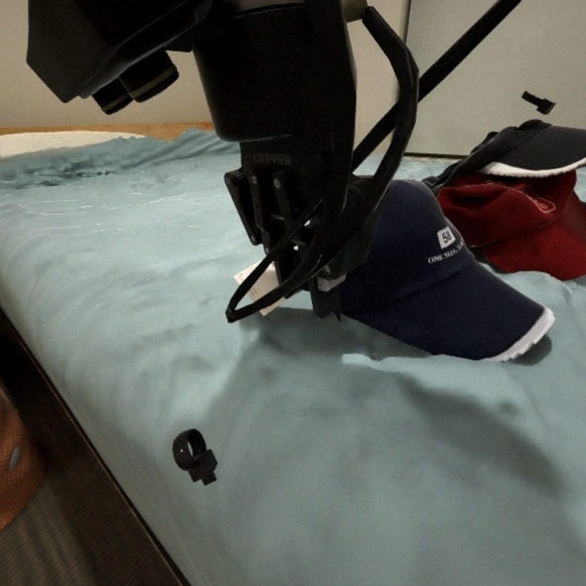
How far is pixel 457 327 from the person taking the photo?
24.7 cm

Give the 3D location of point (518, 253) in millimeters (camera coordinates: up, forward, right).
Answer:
(49, 375, 283)

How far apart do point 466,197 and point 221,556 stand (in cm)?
45.0

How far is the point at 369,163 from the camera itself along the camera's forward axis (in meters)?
1.312

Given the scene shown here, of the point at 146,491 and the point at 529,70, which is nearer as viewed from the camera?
the point at 146,491

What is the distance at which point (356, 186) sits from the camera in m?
0.146

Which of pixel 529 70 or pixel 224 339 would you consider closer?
pixel 224 339

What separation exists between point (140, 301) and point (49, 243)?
303mm

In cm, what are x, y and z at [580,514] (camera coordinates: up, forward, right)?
(-10.8, 14.7, 14.1)

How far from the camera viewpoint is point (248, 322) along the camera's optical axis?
10.64 inches

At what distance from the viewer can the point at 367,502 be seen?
0.157 meters

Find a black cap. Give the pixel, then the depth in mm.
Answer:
(544, 144), 359 mm

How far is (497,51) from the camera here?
1395 mm

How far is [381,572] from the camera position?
14.2 cm

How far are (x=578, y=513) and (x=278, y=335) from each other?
209 millimetres

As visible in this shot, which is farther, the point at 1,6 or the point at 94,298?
the point at 1,6

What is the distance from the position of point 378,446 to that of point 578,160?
1.300 feet

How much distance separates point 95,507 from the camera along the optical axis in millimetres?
909
